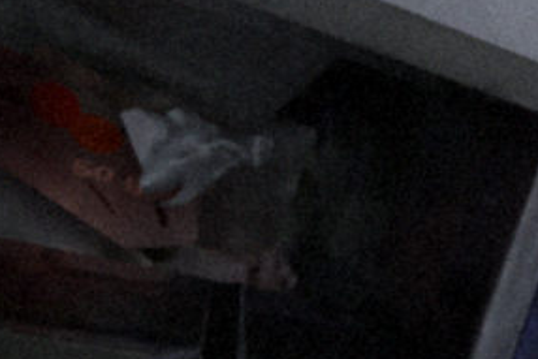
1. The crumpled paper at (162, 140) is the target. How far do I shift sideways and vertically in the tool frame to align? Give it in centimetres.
left: 8.6, down: 1.2
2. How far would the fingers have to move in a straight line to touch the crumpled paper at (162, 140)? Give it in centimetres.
22.6
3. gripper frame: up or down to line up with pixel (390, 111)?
down
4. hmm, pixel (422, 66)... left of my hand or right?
right
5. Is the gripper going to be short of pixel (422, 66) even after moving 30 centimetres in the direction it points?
No
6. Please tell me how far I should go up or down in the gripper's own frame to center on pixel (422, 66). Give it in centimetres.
up: 4.1
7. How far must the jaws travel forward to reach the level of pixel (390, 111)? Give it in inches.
16.2
